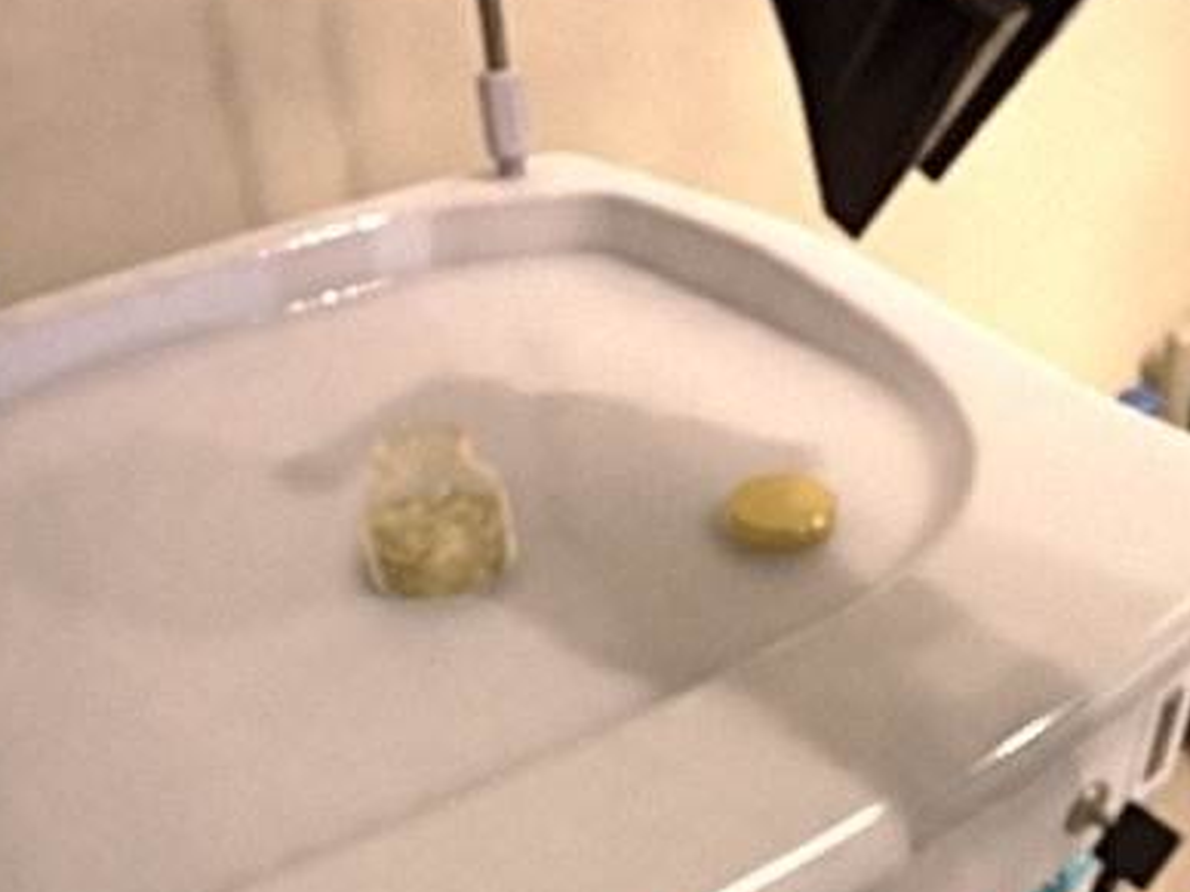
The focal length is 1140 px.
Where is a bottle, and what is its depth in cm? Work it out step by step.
Position in the image: (432, 521)
Edges: (415, 418), (451, 599)
Span in the image = sqrt((451 - 415)^2 + (599 - 418)^2) = 185 px
Real span ≈ 6.0 cm
Depth = focal length * real span / span in the image = 1140 * 6.0 / 185 = 37.0 cm
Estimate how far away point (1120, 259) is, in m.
1.278
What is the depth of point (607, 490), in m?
0.405
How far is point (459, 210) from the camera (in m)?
0.628
